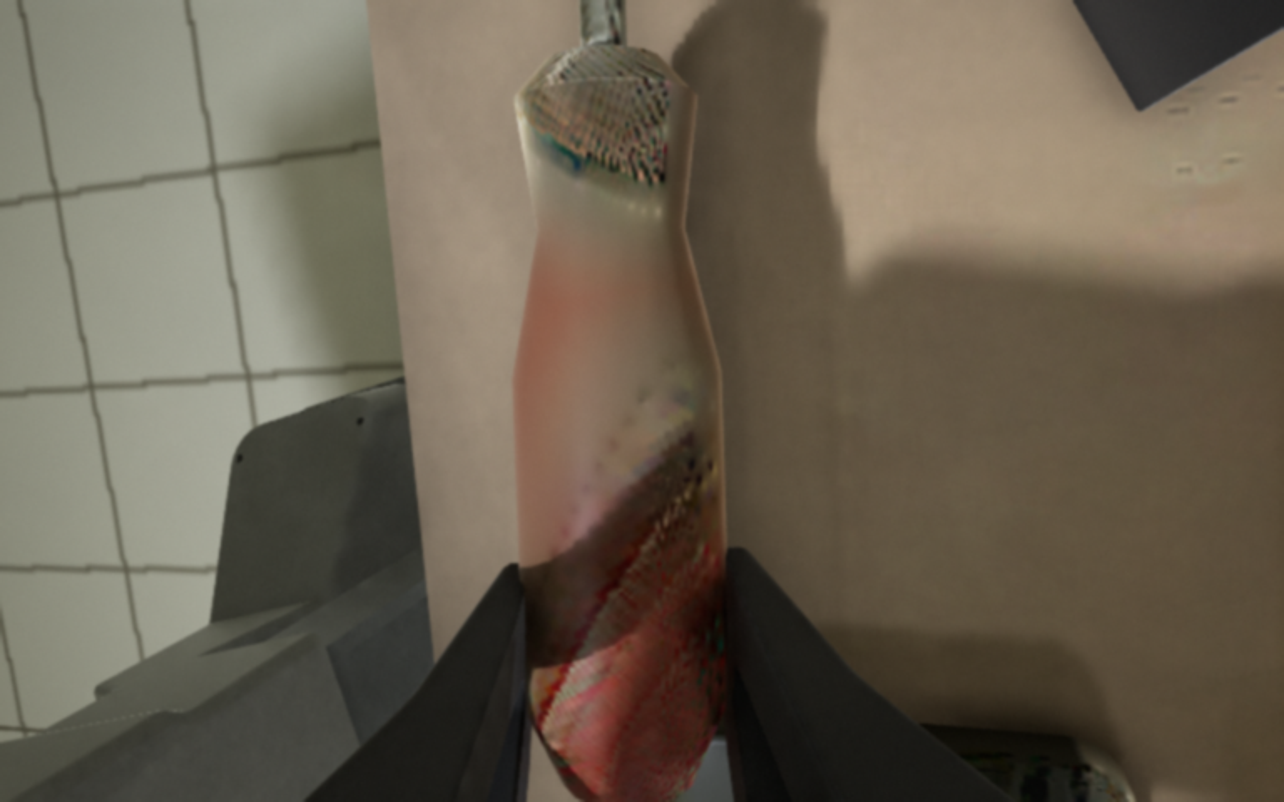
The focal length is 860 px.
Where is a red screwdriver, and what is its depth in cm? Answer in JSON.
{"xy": [627, 421], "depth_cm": 9.4}
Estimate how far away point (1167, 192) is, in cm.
11.6
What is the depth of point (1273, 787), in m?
0.125
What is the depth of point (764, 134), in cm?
13.0
